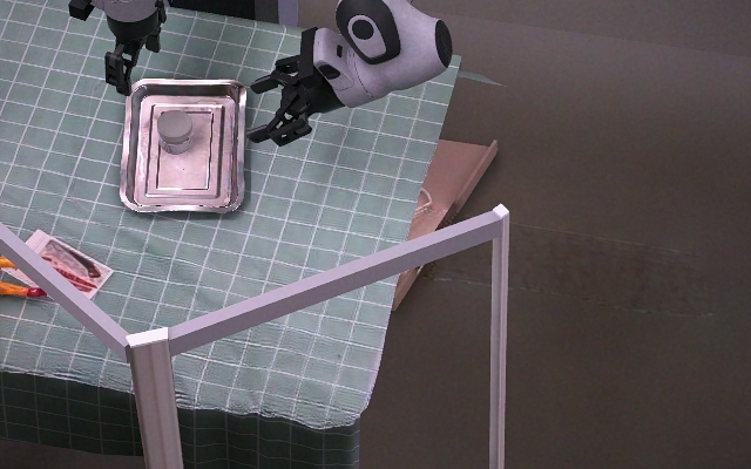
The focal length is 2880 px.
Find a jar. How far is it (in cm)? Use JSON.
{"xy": [167, 145], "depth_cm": 434.9}
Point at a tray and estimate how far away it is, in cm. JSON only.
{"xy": [217, 103], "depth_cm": 442.5}
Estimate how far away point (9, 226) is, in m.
4.281
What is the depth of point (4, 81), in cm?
445.0
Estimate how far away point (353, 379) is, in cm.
412.7
